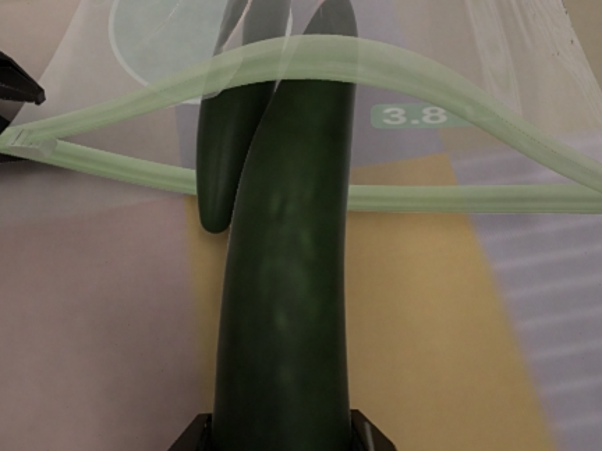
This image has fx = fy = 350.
If I'm looking through this camera, how far away is the green cucumber @ (291, 192)?
Approx. 109mm.
Find the real distance, not the image one, between the green cucumber @ (291, 192) and the surface at (205, 157).
Approx. 46mm.
Please estimate how far the surface at (66, 433) lies from the surface at (304, 105).
Approx. 166mm.
Let me know whether the surface at (340, 201) is farther from the camera than 80mm. Answer yes or no.
Yes.
Compute the depth of the surface at (66, 433) in camera coordinates.
Approx. 148mm.
